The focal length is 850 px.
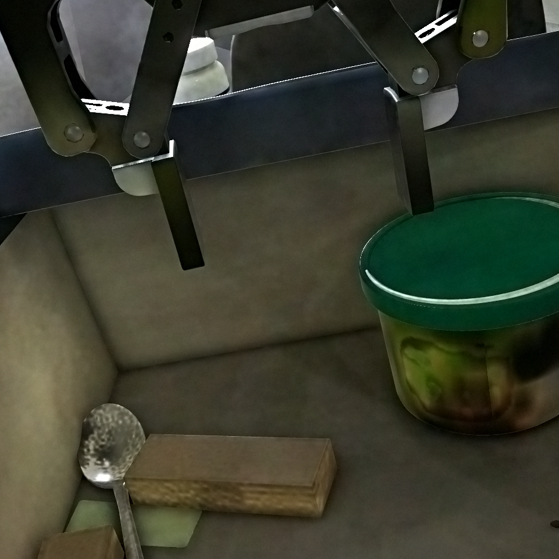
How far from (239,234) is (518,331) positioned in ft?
0.45

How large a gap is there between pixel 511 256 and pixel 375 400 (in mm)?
84

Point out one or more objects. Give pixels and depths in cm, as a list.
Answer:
- metal spoon (102,429): 35.8 cm
- wooden block (200,465): 31.2 cm

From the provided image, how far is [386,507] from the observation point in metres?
0.29

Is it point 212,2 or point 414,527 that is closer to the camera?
point 212,2

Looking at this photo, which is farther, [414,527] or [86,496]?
[86,496]

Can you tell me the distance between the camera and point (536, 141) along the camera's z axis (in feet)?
1.16

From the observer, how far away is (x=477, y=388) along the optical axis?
301 mm

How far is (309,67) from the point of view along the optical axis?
1.03 meters

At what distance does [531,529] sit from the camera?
0.27 metres

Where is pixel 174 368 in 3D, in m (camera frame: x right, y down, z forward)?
(-0.050, 0.042, 0.402)

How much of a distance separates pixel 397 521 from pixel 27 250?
180 mm

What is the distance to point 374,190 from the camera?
0.36 metres

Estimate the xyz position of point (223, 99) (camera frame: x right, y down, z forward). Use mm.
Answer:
(-21, -68, 322)

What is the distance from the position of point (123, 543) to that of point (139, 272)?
0.13m

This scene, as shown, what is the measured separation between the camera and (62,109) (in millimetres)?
235

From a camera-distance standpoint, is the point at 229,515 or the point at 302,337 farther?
the point at 302,337

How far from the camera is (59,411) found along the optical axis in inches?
13.41
